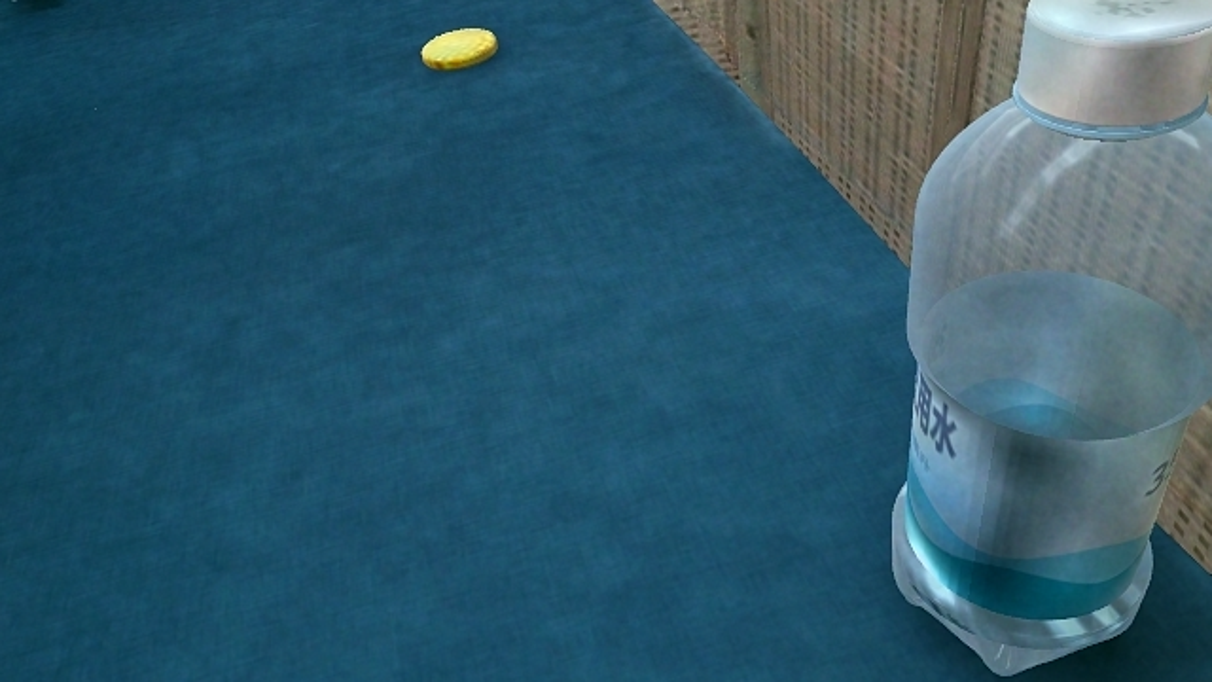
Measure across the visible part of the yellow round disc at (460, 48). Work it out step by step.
True size ≈ 4.8 cm
Endpoints: (422, 58), (496, 40)
Size in the image = √((496 − 422)² + (58 − 40)²) = 76 px
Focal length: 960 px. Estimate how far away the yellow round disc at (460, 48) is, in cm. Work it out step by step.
Depth = focal length × true size ÷ size in the image = 960 × 4.8 ÷ 76 = 60.6 cm
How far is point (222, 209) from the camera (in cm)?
49.8
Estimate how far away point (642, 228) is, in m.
0.428
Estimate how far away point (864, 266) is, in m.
0.384
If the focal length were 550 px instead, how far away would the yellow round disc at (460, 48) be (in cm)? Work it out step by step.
Depth = focal length × true size ÷ size in the image = 550 × 4.8 ÷ 76 = 34.7 cm
